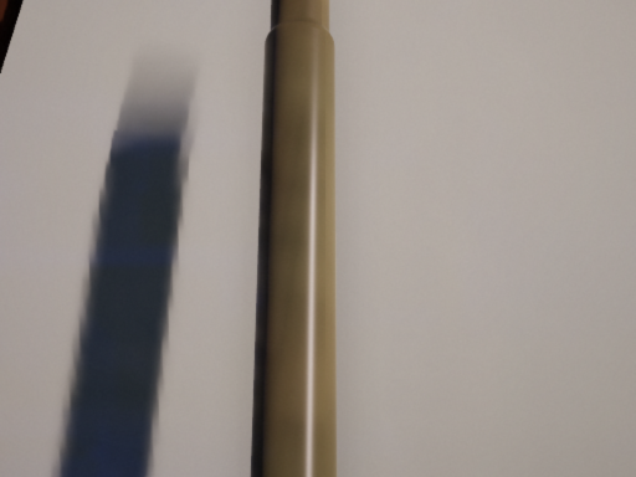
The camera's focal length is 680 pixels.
Query: What is the distance between the pen at [288, 215] and point [104, 13], measured point to point? A rough figure will do. Reply in plain English.
Result: Looks like 3 inches.
Query: What is the depth value of the pen at [288, 215]? A rough figure will do. Reply in plain English.
Result: Around 3 inches.
Query: what depth is point [258, 103] at
A rough figure will do. Reply in plain English.
Result: Point [258, 103] sits about 5 inches away.
Query: How far back from the lens is point [162, 52]? A rough figure will do. Reply in plain English.
Result: Approximately 5 inches.
Query: depth from camera for point [104, 13]
A rough figure will do. Reply in plain English.
Result: Close to 5 inches.
Query: What's the distance from my viewpoint to point [523, 93]? A rough figure will do. Reply in plain English.
Result: Somewhere near 5 inches.
Query: delta depth point [496, 390] vs point [298, 75]? A rough figure will do. Reply in plain English.
Result: The gap is 1 inch.
